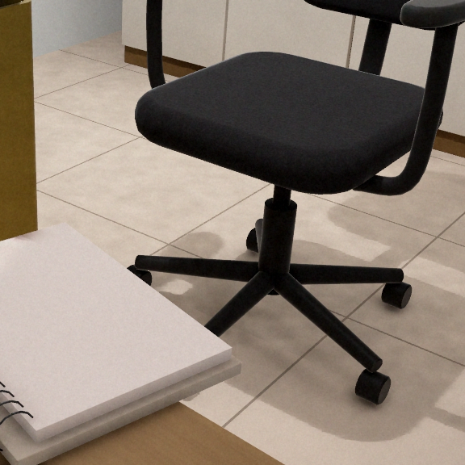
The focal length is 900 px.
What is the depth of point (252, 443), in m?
1.48
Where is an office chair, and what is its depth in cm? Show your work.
Pixel: (335, 110)
Endpoints: (138, 130), (400, 195)
Size in pixels = sqrt((400 - 138)^2 + (195 - 130)^2) = 270 px
Actual size: about 43.7 cm
Depth = focal length * actual size / size in pixels = 900 * 43.7 / 270 = 145.7 cm
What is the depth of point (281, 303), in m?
1.85
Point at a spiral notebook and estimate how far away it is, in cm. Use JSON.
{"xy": [59, 364], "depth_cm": 42.5}
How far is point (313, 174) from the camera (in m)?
1.34
